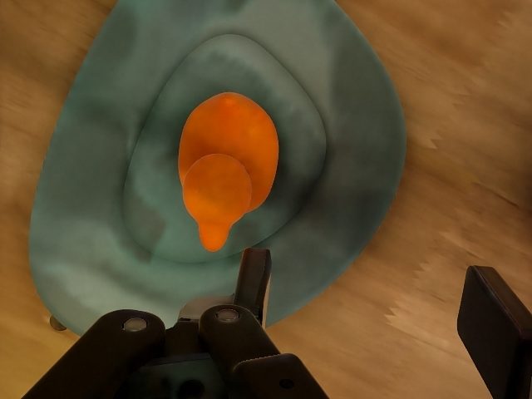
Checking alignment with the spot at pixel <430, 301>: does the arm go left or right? right
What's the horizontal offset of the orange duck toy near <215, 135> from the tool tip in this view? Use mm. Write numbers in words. left forty-eight millimetres
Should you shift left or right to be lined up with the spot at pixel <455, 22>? right
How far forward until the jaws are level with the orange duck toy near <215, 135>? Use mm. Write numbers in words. forty-eight millimetres
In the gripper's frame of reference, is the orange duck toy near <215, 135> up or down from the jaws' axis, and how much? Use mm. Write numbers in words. up thirty-three millimetres
